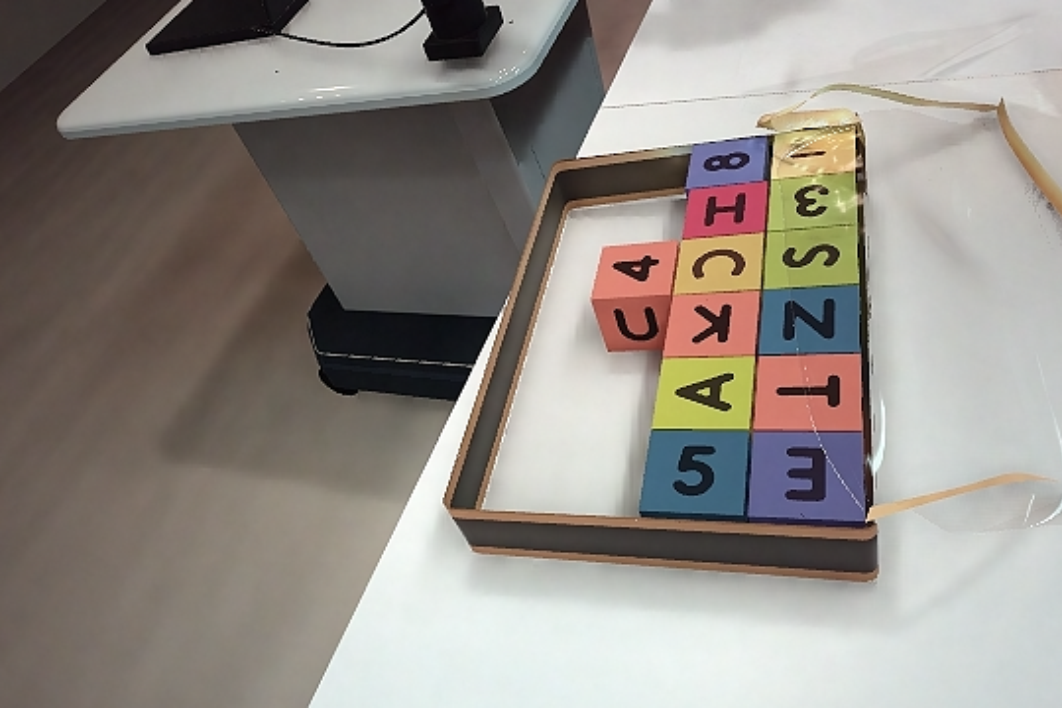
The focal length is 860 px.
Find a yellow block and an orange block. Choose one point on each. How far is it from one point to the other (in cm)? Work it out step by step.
Yellow block: at (701, 266), depth ≈ 52.1 cm
Orange block: at (628, 319), depth ≈ 54.0 cm
Gap across the image ≈ 5.1 cm
Depth gap = 54.0 − 52.1 = 1.9 cm
Total distance = √(gap across the image² + depth gap²) = √(5.1² + 1.9²) = 5.4 cm
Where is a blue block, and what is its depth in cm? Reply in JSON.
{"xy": [677, 474], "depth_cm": 42.8}
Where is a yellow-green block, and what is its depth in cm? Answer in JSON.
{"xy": [720, 388], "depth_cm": 45.5}
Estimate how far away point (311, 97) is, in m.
1.036
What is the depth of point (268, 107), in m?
1.072
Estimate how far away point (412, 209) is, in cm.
143.0
